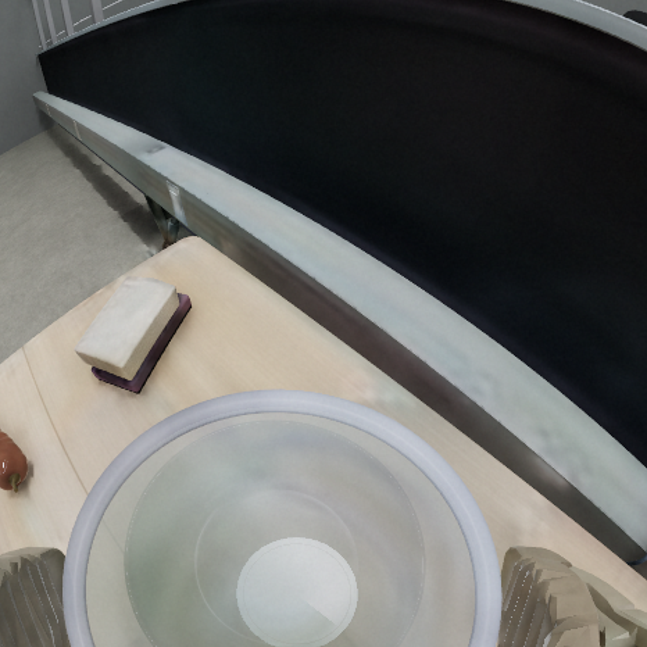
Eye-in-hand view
**Question:** The off-white rectangular sponge at (139, 306) and the translucent plastic cup at (222, 628): which one is nearer to the camera?
**Answer:** translucent plastic cup

**Question:** Tell me how far into the scene the dark purple rectangular block at (157, 347) sits, measured from the camera. (in cm) Round it.
**Answer:** 37

**Question:** Depth reading at the reddish-brown pepper at (15, 471), in cm? Round it.
**Answer:** 26

**Question:** Depth check: which is nearer the camera, the point at (118, 77) or the point at (619, 320)?
**Answer:** point at (619, 320)

**Question:** How much distance separates the camera from the point at (440, 343), in cm? Round it.
**Answer:** 43

**Question:** Which is the far one, the point at (643, 490) or the point at (50, 264)?
**Answer:** point at (50, 264)

**Question:** How distant is the reddish-brown pepper at (15, 471) from the translucent plastic cup at (222, 628), in cm? Round it.
**Answer:** 29

**Question:** Tell me how far it is between the point at (50, 264) and the off-white rectangular sponge at (139, 306). (in cm) Round it.
**Answer:** 124

